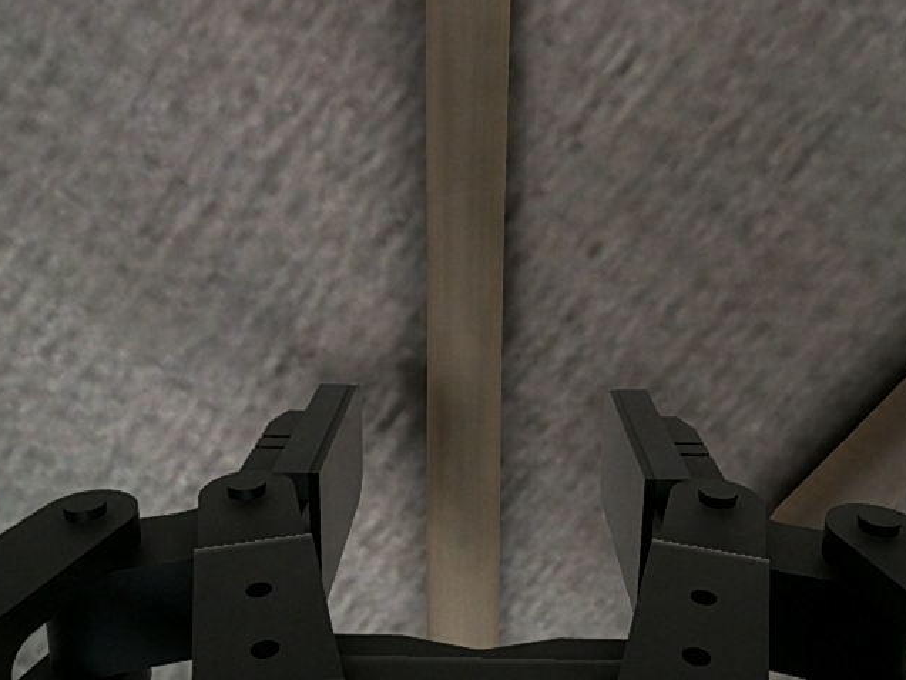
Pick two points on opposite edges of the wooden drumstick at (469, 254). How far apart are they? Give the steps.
Physical span ≈ 1.4 cm
Opposite edges: (427, 254), (502, 254)
Span in pixels = 502 - 427 = 75 px
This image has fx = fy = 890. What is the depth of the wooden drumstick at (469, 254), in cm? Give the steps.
Depth = focal length * physical span / span in pixels = 890 * 1.4 / 75 = 16.6 cm
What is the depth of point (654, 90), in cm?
16.9
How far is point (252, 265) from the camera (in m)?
0.177
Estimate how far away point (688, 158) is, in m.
0.172
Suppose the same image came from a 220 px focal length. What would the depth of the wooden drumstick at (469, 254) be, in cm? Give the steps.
Depth = focal length * physical span / span in pixels = 220 * 1.4 / 75 = 4.1 cm
